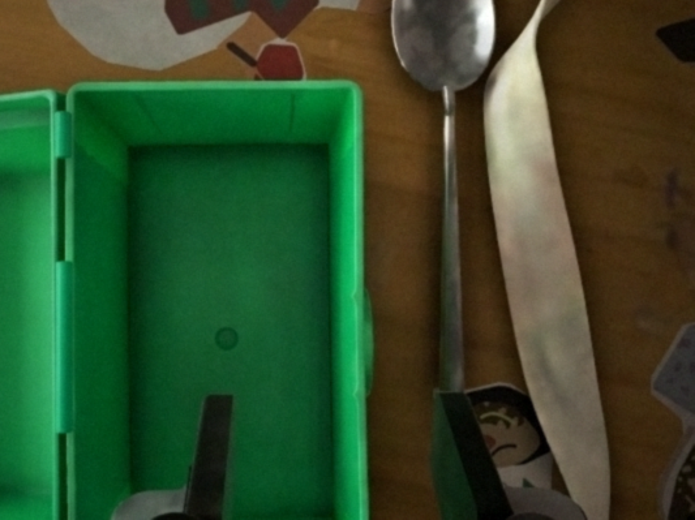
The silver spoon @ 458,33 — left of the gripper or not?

Nope

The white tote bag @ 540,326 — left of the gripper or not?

Nope

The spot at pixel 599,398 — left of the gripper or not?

Nope

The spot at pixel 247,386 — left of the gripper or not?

Yep

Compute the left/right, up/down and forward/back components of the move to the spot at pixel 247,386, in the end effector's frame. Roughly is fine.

Left by 2cm; down by 4cm; forward by 8cm

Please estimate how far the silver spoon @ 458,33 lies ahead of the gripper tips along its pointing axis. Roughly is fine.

Approximately 13cm

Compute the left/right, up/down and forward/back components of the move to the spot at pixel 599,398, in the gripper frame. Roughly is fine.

Right by 9cm; down by 4cm; forward by 8cm

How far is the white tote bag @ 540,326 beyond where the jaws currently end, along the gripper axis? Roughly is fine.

Approximately 9cm

